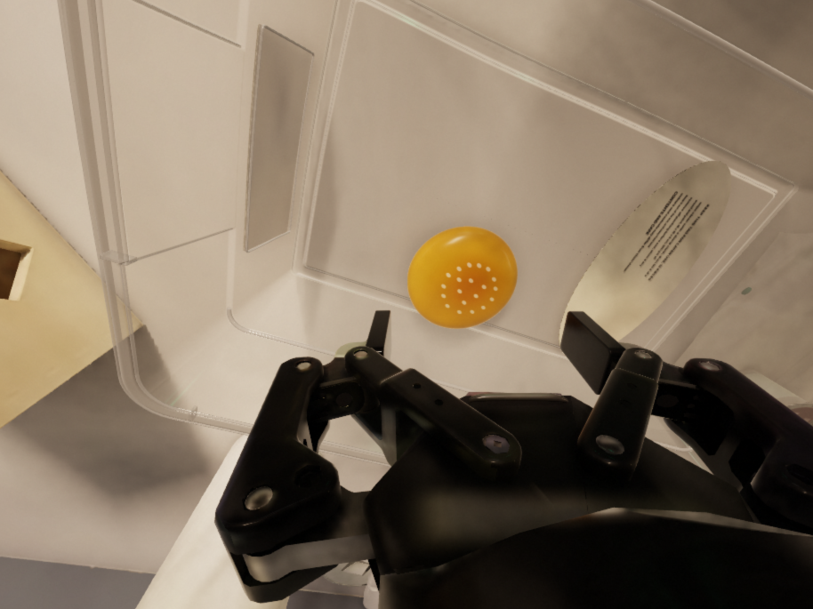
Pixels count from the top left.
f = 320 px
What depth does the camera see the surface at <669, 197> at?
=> 191 millimeters
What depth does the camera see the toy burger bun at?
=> 202 millimeters
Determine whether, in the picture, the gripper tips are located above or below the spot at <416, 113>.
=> below
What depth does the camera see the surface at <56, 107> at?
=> 172 millimeters
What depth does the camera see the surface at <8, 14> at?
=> 154 millimeters
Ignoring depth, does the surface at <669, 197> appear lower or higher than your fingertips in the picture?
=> higher
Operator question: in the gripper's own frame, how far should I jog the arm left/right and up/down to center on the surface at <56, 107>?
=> 222 millimeters left, 103 millimeters up
